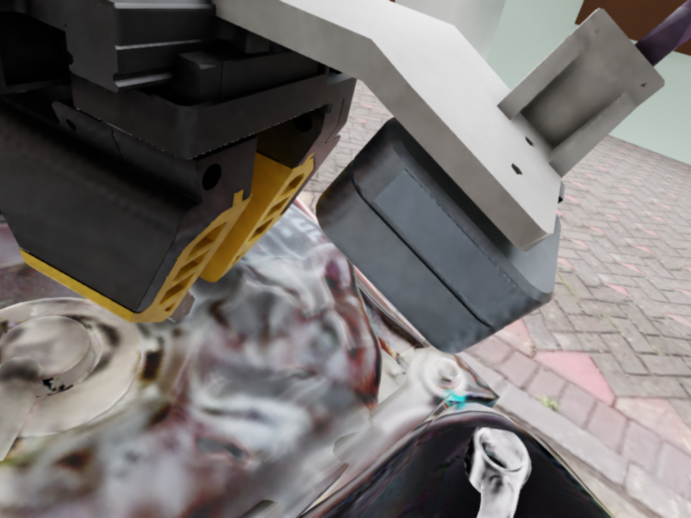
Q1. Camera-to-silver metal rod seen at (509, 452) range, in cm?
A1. Close to 18 cm.

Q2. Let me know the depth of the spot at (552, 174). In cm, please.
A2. The camera is 9 cm from the spot at (552, 174).

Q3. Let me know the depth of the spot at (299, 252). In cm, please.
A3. Estimated at 20 cm.

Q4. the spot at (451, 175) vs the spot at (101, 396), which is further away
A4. It's the spot at (101, 396).

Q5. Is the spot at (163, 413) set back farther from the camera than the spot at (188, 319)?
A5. No

